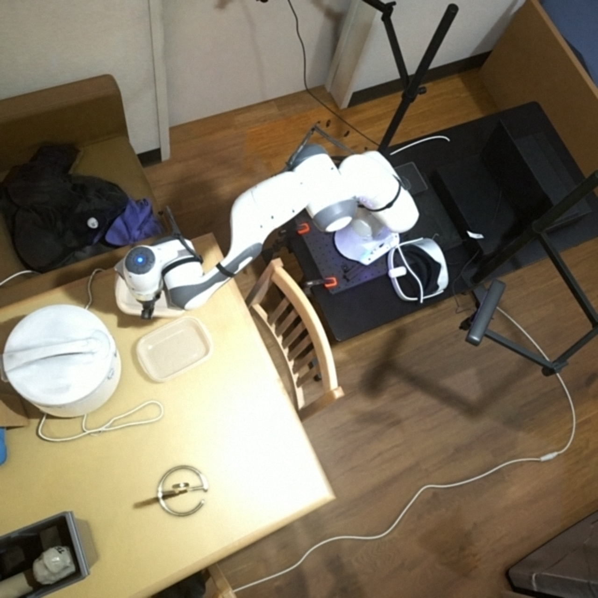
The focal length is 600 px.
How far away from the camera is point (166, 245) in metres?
1.44

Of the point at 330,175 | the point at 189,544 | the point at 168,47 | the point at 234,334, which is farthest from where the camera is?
the point at 168,47

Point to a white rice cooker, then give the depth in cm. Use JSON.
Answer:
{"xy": [68, 339], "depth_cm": 154.1}

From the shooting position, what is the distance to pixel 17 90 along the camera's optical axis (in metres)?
2.09

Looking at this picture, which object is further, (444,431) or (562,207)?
(444,431)

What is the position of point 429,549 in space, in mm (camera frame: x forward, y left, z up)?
(2506, -539, -1039)

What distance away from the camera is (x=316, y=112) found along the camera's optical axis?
3.12 metres

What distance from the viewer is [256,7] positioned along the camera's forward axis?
2.44m

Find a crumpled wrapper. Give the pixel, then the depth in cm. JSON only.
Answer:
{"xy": [46, 565], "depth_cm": 123.9}

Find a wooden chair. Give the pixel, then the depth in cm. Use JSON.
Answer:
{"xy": [277, 273], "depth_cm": 185.1}

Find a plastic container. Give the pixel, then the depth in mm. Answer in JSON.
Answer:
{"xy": [169, 356], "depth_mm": 1795}

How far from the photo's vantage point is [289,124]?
10.067ft

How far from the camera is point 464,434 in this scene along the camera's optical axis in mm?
2693

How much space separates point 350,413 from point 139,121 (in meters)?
1.53

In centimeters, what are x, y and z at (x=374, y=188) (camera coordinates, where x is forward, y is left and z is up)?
(148.0, -18.5, 27.0)

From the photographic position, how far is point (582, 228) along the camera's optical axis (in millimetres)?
2257

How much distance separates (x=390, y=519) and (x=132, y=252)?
1704 mm

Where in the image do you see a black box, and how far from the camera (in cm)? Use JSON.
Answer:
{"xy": [473, 202], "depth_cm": 210.7}

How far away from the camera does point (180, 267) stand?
1432mm

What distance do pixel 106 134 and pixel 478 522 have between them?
2217 mm

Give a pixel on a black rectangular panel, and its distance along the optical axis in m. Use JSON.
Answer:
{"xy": [530, 164], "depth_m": 2.180}

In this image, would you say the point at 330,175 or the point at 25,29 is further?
the point at 25,29

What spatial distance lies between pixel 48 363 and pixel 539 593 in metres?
1.97
